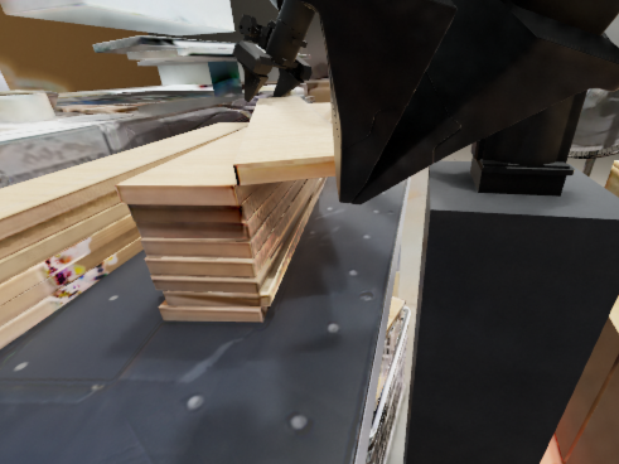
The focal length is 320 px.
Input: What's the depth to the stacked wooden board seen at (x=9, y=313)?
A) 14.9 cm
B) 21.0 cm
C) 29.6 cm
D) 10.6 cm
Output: C
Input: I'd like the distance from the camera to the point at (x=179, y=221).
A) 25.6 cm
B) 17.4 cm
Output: A
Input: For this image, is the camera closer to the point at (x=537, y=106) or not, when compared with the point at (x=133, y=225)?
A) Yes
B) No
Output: A
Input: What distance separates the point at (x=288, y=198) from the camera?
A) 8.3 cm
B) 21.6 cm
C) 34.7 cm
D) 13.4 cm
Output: C
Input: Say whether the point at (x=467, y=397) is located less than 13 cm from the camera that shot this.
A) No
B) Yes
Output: A
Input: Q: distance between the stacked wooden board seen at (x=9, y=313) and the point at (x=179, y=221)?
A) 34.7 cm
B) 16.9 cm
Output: B
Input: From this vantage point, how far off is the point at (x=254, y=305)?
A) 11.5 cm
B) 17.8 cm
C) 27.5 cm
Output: C
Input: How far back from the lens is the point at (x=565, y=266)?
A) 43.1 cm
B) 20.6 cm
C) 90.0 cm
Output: B
